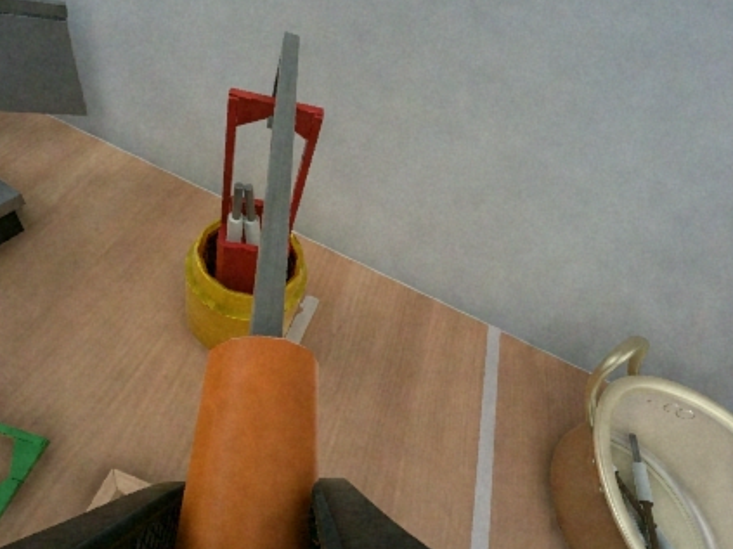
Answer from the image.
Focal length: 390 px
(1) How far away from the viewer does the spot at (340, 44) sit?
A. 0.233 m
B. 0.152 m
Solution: A
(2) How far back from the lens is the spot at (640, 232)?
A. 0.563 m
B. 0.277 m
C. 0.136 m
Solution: B
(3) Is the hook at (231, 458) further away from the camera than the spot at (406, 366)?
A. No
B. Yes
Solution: A
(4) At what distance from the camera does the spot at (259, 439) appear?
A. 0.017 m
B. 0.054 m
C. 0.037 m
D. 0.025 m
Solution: B
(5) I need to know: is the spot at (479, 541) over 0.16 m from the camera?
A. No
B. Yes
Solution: B
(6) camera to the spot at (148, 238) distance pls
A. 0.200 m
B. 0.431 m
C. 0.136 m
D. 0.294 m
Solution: D
